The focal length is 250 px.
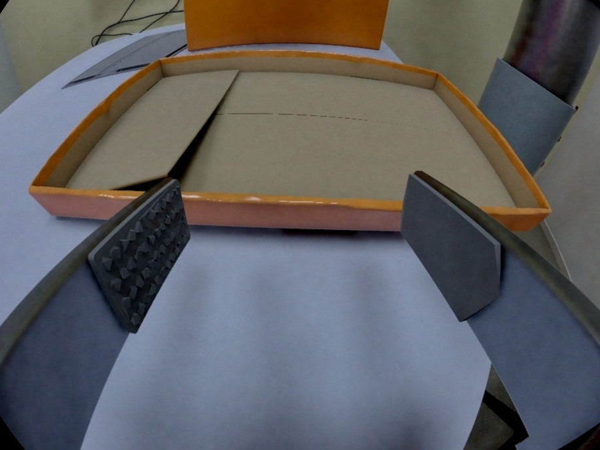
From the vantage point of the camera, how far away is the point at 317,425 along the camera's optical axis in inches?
3.39

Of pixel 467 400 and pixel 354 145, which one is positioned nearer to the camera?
pixel 467 400

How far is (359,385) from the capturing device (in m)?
0.097

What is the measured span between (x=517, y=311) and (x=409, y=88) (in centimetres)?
34.0

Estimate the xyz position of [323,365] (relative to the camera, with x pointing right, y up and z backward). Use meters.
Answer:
(0.010, -0.064, -0.103)

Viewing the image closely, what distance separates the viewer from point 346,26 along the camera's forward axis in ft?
1.262

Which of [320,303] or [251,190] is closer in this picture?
[320,303]

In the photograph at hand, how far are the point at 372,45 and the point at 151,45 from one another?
21.40 inches

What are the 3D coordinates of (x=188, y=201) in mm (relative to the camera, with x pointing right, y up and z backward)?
(-53, 11, -113)

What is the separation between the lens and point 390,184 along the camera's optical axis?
0.550ft

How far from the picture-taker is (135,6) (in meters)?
0.607

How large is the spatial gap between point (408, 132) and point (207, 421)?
10.21 inches

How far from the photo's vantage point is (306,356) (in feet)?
0.347

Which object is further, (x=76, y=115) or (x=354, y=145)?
(x=76, y=115)

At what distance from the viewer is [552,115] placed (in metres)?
0.225

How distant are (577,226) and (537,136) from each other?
4.356 ft

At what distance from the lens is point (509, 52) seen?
9.64 inches
